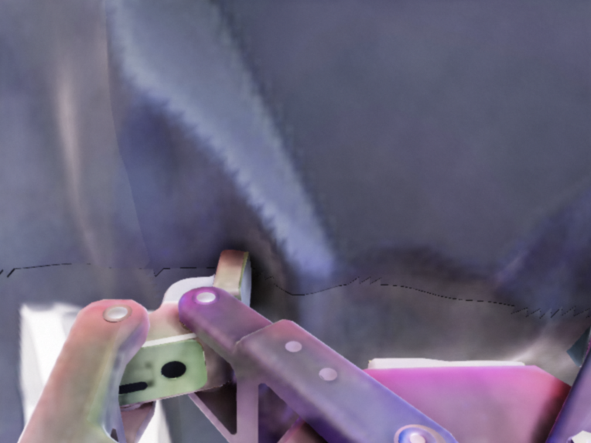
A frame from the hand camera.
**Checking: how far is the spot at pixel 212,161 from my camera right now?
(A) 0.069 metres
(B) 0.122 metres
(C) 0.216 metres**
(B) 0.122 metres

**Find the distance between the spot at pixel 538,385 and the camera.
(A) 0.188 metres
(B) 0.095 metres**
(B) 0.095 metres

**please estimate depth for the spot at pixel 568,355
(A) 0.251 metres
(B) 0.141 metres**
(B) 0.141 metres

